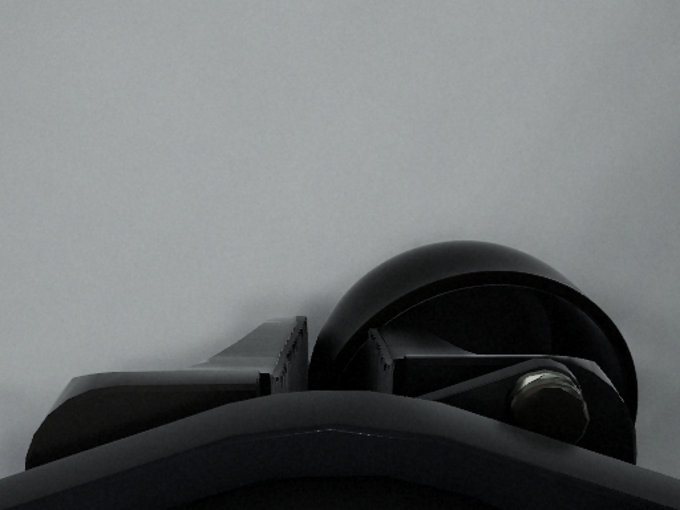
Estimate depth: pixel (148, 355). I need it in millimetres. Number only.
237
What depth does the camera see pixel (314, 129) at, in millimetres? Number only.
213
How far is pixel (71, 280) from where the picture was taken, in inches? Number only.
9.0
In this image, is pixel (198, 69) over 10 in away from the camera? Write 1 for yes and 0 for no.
0
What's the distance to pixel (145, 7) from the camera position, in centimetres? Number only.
20.0
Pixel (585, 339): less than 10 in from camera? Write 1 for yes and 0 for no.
1
